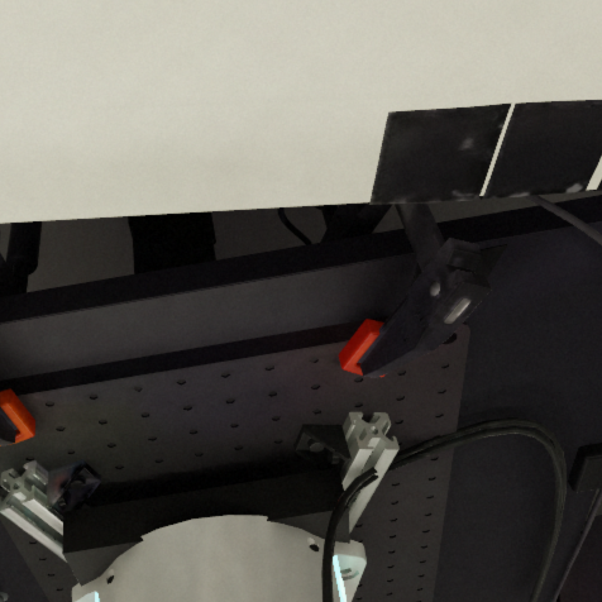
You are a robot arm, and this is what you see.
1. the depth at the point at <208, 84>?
about 28.3 centimeters
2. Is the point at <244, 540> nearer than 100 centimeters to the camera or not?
yes
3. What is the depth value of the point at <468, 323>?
about 47.7 centimeters
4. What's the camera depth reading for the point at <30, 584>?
about 62.2 centimeters
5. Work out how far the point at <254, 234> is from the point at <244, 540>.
about 102.9 centimeters
